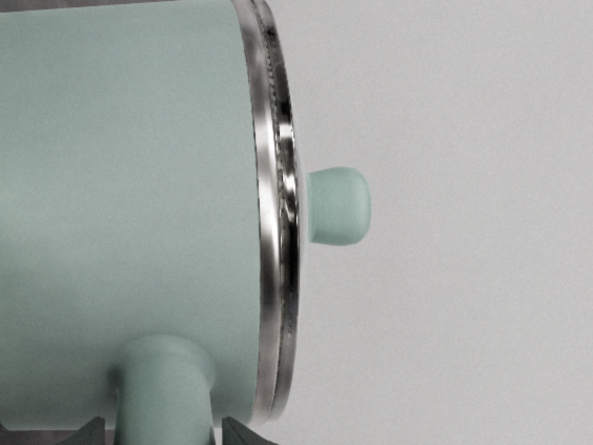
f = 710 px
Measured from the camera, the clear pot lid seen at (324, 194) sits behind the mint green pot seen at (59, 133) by 7.7 centimetres.
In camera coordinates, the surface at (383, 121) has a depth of 58.6 centimetres.
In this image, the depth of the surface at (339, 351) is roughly 50.1 centimetres.
